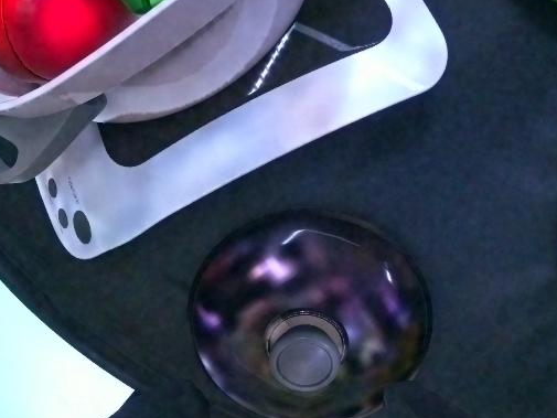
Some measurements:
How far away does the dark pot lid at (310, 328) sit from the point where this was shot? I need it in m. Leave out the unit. 0.113
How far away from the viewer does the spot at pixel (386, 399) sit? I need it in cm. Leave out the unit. 6.4
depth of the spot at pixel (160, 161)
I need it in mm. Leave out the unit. 102
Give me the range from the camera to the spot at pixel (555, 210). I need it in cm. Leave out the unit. 11.6
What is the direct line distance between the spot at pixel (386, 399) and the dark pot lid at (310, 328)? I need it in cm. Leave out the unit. 5.2
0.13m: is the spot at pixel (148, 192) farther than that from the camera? No
